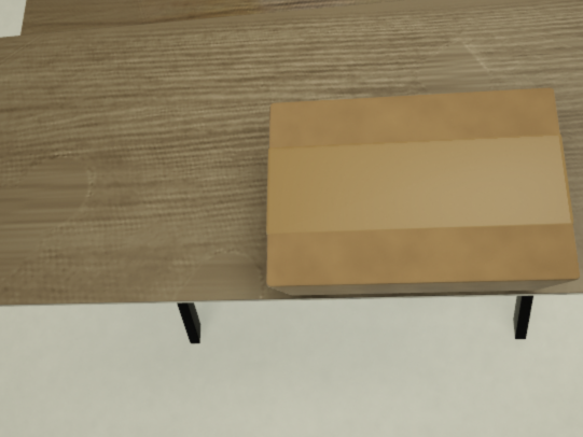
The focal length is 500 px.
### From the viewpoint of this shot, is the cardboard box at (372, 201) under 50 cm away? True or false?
True

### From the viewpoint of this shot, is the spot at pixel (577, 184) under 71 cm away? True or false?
True

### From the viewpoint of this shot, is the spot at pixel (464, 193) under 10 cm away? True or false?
False

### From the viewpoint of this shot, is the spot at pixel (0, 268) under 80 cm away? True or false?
True

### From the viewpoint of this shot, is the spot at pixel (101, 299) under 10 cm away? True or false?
False

